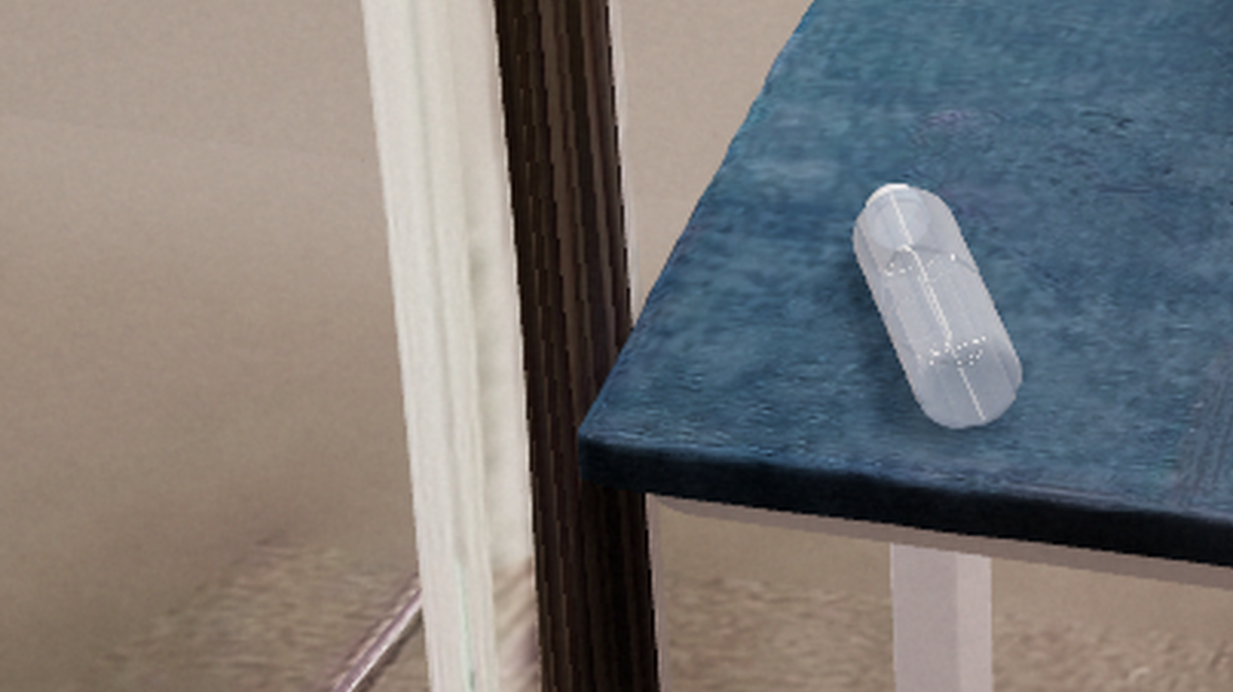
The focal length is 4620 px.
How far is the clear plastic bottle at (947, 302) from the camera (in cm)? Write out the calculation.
Actual span ≈ 5.5 cm
Opposite edges: (887, 330), (985, 285)
Apparent span = sqrt((985 - 887)^2 + (330 - 285)^2) = 108 px
Depth = focal length * actual span / apparent span = 4620 * 5.5 / 108 = 235.3 cm
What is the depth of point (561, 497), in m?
2.29
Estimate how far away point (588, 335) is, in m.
2.37
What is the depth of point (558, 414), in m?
2.28
